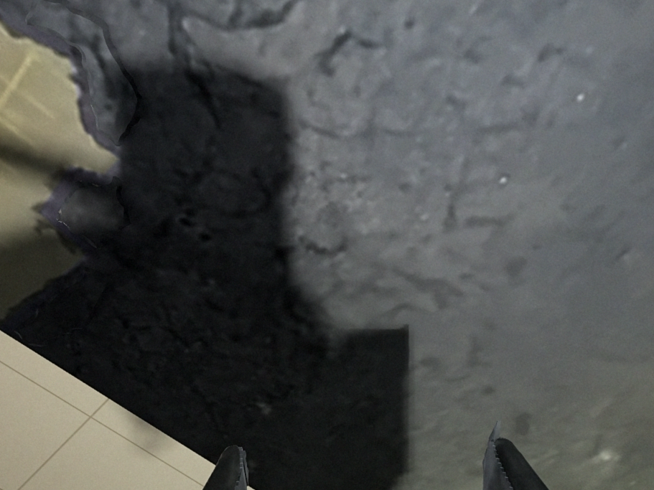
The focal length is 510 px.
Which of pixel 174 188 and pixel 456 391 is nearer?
pixel 174 188

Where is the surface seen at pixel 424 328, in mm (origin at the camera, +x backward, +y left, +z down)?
(-157, -30, 26)

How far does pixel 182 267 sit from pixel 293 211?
0.124 feet

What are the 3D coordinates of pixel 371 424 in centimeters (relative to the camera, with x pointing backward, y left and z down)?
(-17.4, -1.5, 6.2)

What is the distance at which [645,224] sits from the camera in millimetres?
140

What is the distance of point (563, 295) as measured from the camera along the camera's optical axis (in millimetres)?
150

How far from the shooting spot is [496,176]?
0.135 metres

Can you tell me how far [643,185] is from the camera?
135 mm

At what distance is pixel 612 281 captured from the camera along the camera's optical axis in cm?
14.8

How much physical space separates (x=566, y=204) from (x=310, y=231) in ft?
0.233

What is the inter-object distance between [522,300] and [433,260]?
1.22 inches

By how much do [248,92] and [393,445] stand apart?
127 millimetres

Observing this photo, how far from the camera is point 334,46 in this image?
4.86 inches

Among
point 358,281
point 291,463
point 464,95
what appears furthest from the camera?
point 291,463

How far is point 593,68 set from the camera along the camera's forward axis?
12.3 centimetres

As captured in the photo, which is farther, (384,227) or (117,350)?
(117,350)

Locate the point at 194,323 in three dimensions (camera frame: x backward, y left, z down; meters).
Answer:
(-0.158, 0.041, 0.024)

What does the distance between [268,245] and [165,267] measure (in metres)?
0.032

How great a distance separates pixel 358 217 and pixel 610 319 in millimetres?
84

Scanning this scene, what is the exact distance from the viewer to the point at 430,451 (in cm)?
17.8

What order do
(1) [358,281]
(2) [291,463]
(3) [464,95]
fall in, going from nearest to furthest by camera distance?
(3) [464,95]
(1) [358,281]
(2) [291,463]

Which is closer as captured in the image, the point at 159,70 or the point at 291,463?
the point at 159,70

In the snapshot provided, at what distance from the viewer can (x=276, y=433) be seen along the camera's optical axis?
0.177m
